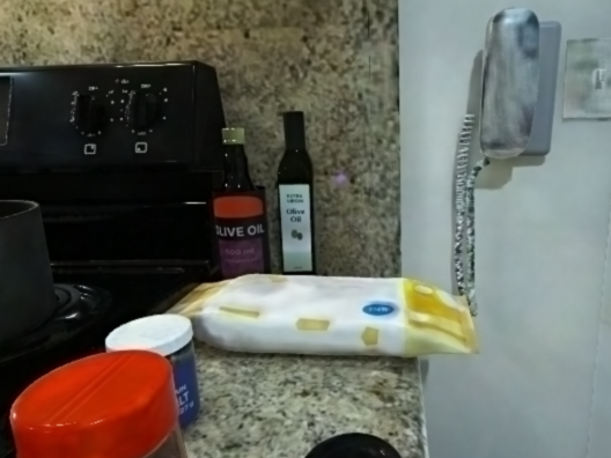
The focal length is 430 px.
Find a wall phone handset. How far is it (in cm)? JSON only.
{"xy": [524, 72], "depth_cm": 57.1}
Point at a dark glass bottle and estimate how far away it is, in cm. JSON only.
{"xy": [297, 246], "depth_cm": 62.6}
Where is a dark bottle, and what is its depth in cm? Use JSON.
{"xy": [238, 196], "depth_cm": 57.1}
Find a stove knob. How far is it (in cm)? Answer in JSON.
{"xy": [86, 110], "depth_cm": 56.8}
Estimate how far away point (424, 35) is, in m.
0.638
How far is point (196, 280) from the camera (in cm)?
57.0
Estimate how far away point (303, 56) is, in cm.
63.9
